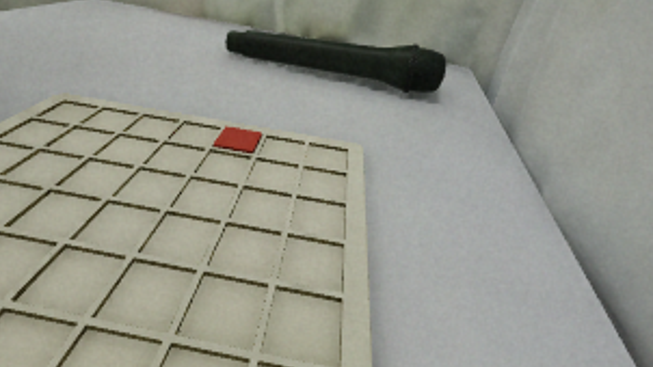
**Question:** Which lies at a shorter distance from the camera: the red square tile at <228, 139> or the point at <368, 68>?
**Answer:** red square tile at <228, 139>

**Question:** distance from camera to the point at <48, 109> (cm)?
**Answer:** 22

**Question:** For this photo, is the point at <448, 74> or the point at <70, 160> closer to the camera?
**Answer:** point at <70, 160>

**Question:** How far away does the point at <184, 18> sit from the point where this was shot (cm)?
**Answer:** 50

